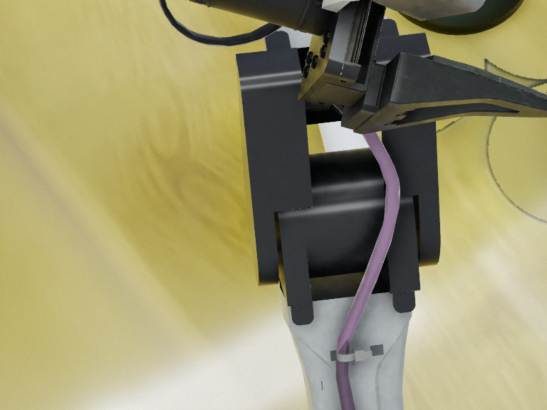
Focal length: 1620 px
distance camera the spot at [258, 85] 74.6 cm
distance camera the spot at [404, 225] 78.3 cm
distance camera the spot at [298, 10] 64.1 cm
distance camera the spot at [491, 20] 120.1 cm
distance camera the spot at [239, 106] 77.8 cm
